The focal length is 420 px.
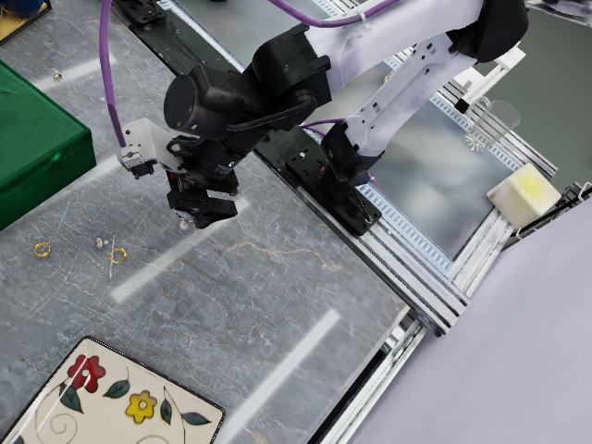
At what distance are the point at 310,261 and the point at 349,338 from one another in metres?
0.14

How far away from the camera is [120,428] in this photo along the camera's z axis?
50.4 cm

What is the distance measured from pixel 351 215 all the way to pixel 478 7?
1.287ft

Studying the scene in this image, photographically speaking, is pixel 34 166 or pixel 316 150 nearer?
pixel 34 166

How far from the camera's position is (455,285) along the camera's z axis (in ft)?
2.50

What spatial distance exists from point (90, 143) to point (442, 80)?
20.18 inches

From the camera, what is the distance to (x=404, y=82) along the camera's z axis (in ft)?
1.81

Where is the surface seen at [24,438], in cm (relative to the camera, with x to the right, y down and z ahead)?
(-30.5, 24.4, 46.7)

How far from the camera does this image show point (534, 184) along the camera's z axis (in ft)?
2.82

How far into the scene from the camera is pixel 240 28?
94.1 centimetres

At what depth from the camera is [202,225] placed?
603 mm

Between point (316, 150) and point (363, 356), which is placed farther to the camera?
point (316, 150)

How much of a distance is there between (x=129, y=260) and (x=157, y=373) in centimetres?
17.5

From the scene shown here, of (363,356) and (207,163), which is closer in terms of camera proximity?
(207,163)

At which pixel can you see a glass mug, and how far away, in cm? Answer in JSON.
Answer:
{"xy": [482, 135], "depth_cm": 91.6}

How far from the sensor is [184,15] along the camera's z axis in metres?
0.91

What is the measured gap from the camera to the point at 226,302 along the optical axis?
24.65 inches

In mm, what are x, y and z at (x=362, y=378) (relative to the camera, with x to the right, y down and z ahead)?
(111, 262, 694)
